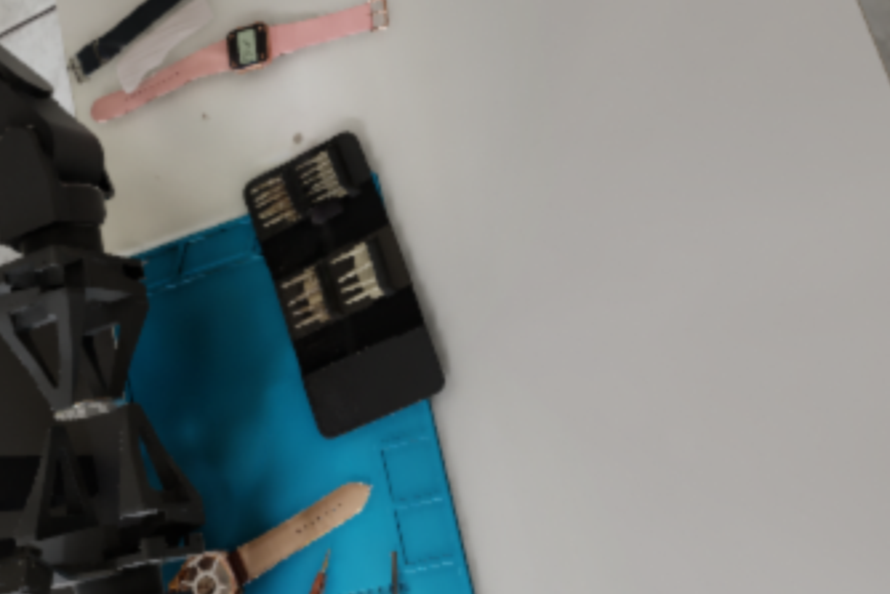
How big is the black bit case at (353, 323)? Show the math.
Real size ≈ 19.9 cm
Opposite edges: (296, 157), (385, 415)
Size in pixels = √((385 - 296)² + (415 - 157)²) = 273 px
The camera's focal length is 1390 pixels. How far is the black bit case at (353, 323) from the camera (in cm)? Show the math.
Distance = focal length · real size / size in pixels = 1390 · 19.9 / 273 = 101.3 cm
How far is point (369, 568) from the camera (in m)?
0.951
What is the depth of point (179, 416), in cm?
105.5
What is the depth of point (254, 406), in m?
1.023
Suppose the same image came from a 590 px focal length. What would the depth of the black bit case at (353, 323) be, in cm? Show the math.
Distance = focal length · real size / size in pixels = 590 · 19.9 / 273 = 43.0 cm
